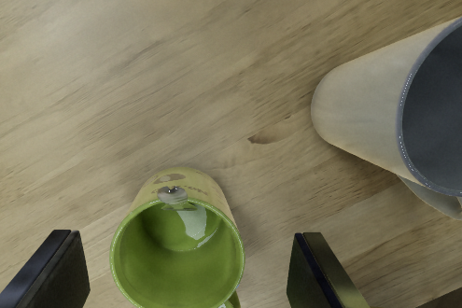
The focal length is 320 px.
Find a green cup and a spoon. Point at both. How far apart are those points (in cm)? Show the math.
Green cup: pixel (198, 265), depth: about 26.5 cm
Spoon: pixel (177, 195), depth: about 12.1 cm
Gap across the image: about 5.9 cm
Depth gap = 26.5 - 12.1 = 14.4 cm
Distance = sqrt(gap across the image^2 + depth gap^2) = sqrt(5.9^2 + 14.4^2) = 15.6 cm
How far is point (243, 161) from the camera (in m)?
0.276
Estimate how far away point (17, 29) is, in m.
0.241
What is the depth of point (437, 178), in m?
0.173
